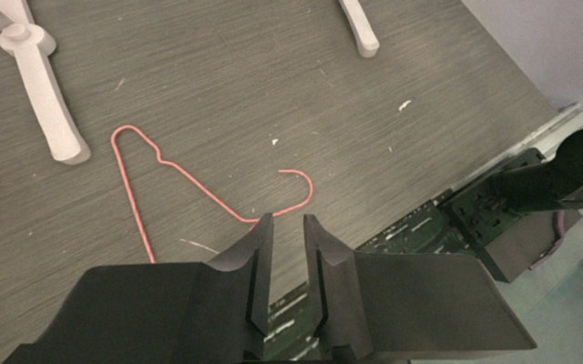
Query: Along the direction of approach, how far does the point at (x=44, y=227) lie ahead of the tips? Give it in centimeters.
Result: 4.7
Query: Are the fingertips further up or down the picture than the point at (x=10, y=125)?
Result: Down.
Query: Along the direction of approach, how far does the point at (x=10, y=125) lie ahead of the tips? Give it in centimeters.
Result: 16.0
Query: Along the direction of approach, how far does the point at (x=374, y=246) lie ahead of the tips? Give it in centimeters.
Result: 3.9
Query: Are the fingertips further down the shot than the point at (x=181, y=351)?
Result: No.
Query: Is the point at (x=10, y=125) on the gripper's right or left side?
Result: left
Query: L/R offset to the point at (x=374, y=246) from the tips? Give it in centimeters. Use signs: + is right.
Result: +11.8
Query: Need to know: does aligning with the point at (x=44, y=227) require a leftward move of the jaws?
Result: Yes.
